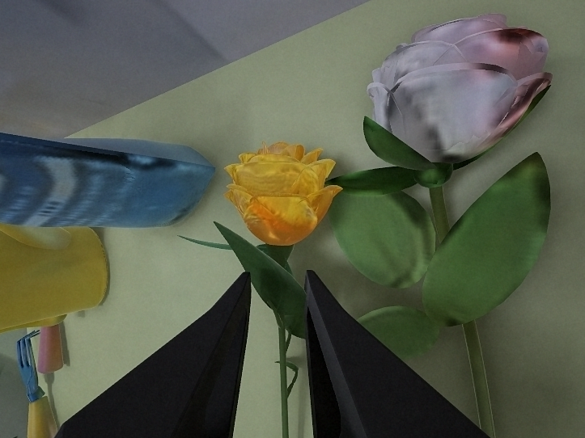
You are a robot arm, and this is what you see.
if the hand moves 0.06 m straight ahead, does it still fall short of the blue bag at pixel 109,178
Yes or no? No.
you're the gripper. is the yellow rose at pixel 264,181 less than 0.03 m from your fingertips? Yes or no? No.
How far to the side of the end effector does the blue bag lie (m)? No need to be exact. 0.09 m to the left.
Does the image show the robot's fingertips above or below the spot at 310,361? Above.
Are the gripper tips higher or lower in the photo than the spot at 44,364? Higher.
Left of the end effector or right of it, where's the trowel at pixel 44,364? Left.
